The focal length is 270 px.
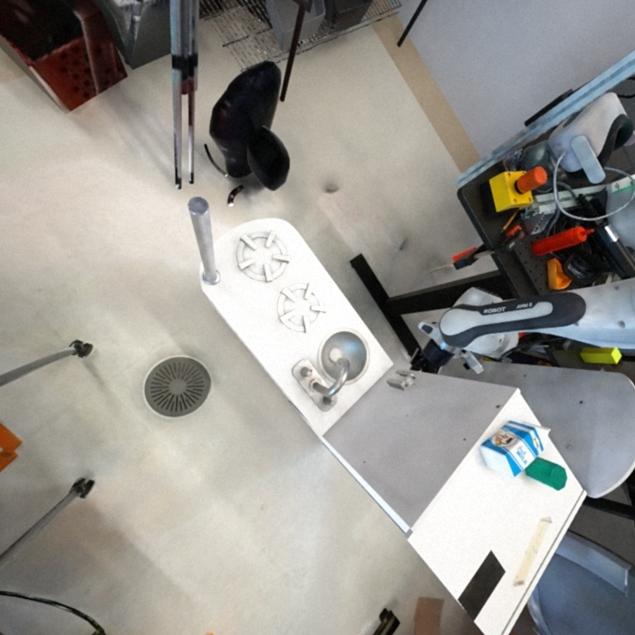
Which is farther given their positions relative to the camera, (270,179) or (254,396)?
(254,396)

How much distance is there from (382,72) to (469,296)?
148.4cm

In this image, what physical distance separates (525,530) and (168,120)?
63.94 inches

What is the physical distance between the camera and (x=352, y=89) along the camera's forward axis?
4.532ft

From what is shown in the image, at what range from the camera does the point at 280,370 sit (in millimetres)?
713

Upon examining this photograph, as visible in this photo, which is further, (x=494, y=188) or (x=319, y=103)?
(x=319, y=103)

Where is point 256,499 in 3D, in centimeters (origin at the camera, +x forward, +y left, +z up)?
(108.7, 24.9, -73.4)

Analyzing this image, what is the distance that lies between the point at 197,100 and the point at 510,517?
1642mm

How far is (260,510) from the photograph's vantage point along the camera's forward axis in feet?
3.572

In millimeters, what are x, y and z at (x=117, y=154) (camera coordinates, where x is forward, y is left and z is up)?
(1026, 762, 619)

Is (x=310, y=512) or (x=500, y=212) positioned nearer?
(x=500, y=212)

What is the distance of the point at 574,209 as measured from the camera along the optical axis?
0.710 metres

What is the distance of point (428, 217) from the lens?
4.834ft

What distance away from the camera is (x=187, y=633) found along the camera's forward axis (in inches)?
38.53

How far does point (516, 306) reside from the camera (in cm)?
49.1

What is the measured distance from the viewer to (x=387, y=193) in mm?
1400

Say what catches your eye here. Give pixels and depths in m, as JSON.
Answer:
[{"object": "red squeeze bottle", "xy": [552, 244], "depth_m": 0.600}, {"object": "green octagonal block", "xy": [543, 476], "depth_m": 0.425}, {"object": "yellow emergency stop box", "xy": [513, 192], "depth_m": 0.573}, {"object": "headset", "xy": [589, 147], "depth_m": 0.553}, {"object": "black red clamp", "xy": [476, 253], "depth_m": 0.663}]

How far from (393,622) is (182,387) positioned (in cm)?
133.9
